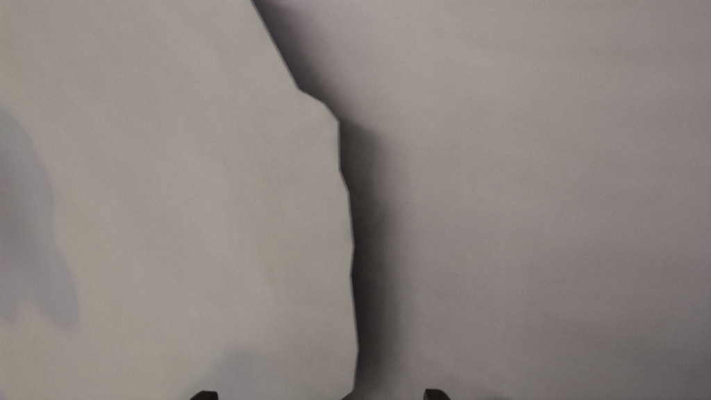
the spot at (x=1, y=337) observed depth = 22.7 cm.
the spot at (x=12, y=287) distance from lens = 21.0 cm.
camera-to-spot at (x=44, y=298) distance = 19.7 cm.
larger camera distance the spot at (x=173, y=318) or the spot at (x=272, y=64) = The spot at (x=173, y=318).
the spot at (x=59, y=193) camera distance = 17.5 cm.
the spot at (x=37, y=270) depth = 19.5 cm.
